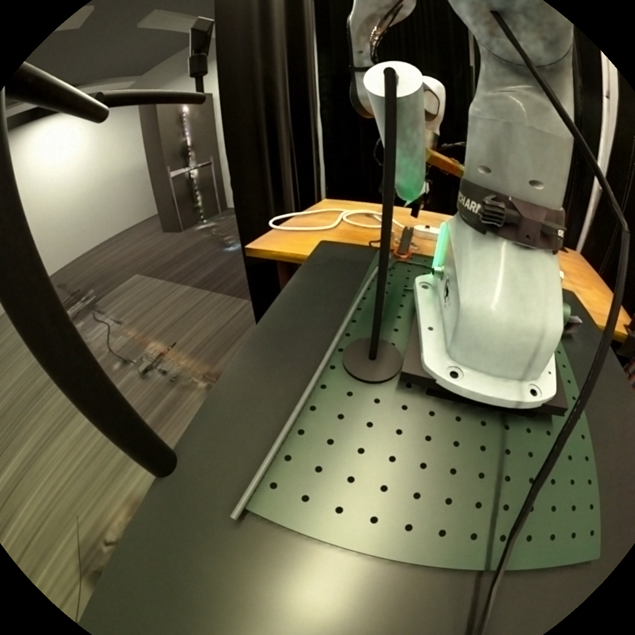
**I'd like the distance from the camera to the stand at (364, 367). Don't use digits.**
Two hundred fifty-one millimetres

**Where along the depth axis is the spot at pixel (169, 317), counting from the camera? Don't use digits.**
One thousand seven hundred sixty millimetres

**what depth is the spot at pixel (175, 430) at
Don't use digits.**
One thousand fifty-five millimetres

**Depth of the spot at pixel (440, 449) from the viewer? Don't use digits.**
One hundred eighty-two millimetres

